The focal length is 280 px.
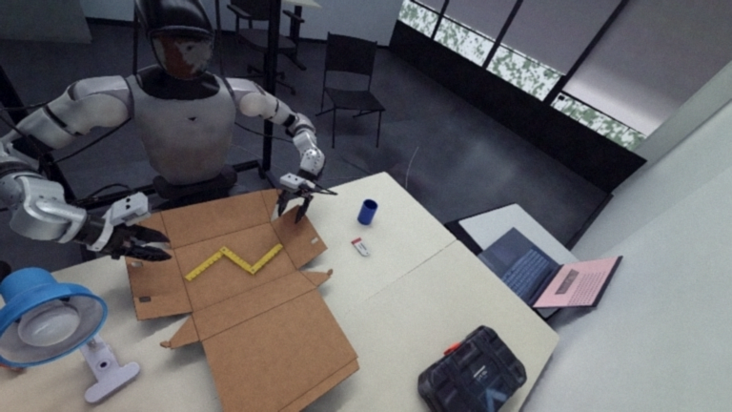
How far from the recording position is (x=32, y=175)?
0.47 meters

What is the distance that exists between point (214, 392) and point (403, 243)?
616 mm

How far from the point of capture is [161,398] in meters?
0.50

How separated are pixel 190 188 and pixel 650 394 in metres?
1.07

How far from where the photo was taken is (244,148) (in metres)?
2.24

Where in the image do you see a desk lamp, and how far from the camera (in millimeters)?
(54, 325), 306 millimeters

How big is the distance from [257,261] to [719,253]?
1071 millimetres

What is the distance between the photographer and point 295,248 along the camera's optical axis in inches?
30.69

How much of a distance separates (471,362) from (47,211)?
2.722 feet

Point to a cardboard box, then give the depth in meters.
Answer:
[302, 352], 0.560 meters

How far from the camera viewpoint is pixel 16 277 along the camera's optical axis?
338mm

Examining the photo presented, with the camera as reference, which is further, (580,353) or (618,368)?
(580,353)

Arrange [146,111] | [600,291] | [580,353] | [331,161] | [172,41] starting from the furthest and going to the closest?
[331,161] → [600,291] → [580,353] → [146,111] → [172,41]

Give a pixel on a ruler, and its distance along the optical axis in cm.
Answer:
[255, 266], 71.4 cm

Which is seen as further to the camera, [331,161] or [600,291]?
[331,161]

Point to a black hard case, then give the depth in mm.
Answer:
(469, 388), 598 mm

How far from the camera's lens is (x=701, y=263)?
2.114 ft

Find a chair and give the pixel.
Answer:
(337,101)

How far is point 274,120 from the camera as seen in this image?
32.16 inches

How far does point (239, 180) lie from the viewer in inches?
78.09

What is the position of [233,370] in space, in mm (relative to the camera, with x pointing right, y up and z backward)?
(-240, -297, -509)

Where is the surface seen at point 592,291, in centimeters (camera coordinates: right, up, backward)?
(79.3, -29.9, -98.6)
